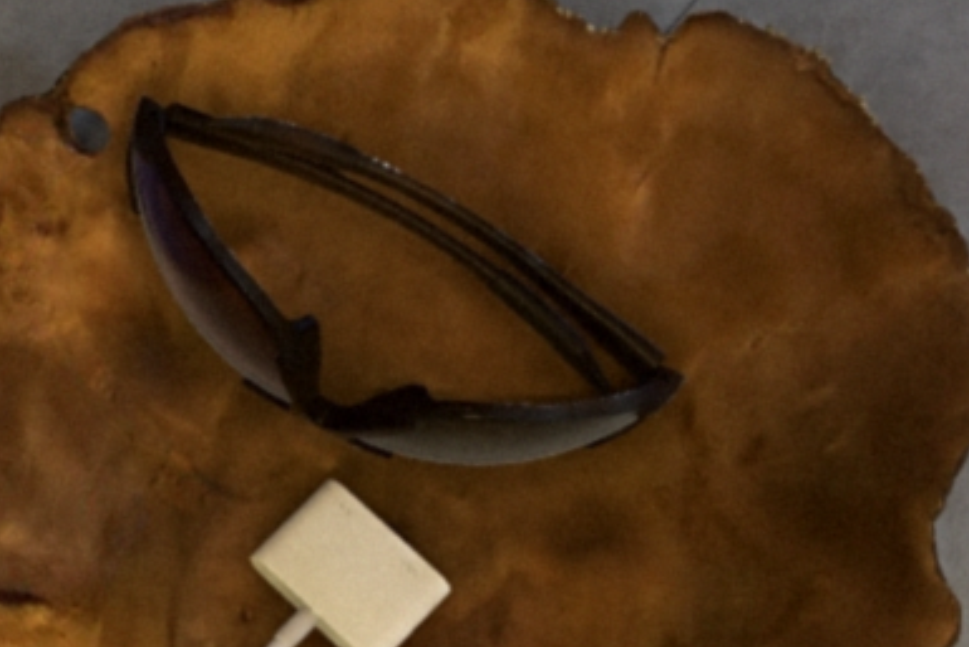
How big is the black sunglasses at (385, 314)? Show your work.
True size ≈ 12.2 cm
Endpoints: (126, 178), (618, 436)
Size in the image = sqrt((618 - 126)^2 + (436 - 178)^2) = 556 px
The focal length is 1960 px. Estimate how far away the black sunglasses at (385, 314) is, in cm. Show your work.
Distance from the camera = focal length * true size / size in the image = 1960 * 12.2 / 556 = 43.0 cm
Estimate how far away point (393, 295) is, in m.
0.46
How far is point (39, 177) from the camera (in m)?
0.45
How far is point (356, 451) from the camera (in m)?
0.45
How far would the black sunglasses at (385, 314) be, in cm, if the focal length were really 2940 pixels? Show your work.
Distance from the camera = focal length * true size / size in the image = 2940 * 12.2 / 556 = 64.5 cm
